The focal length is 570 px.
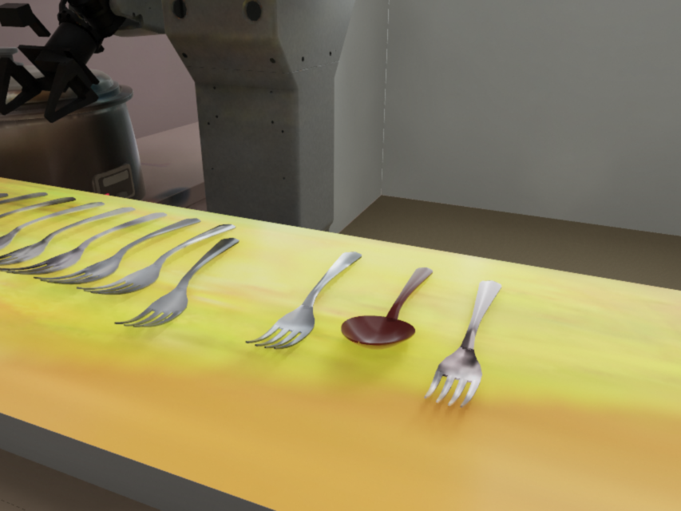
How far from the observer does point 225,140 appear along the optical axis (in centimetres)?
93.0

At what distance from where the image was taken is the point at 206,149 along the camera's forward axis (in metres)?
0.951

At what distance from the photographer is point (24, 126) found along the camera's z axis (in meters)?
0.912

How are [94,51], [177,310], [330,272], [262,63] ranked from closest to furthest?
[177,310] → [330,272] → [262,63] → [94,51]

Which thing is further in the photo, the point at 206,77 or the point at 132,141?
the point at 132,141

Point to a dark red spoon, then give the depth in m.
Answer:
(378,332), 0.373 m

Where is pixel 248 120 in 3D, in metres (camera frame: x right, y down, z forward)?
(-0.146, -0.213, 0.899)

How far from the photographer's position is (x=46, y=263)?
0.466 metres

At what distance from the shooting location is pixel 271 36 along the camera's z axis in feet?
2.518

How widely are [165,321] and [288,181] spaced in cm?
56.2

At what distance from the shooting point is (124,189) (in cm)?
106.4

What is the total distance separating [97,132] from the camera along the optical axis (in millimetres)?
999

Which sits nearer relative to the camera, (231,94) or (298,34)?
(298,34)

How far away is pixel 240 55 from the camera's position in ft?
2.681

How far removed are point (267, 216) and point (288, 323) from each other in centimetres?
58.9

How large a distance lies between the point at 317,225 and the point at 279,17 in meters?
0.364

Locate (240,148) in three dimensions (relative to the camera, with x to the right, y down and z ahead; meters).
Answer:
(-0.163, -0.174, 0.924)

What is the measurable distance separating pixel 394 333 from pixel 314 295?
6.8cm
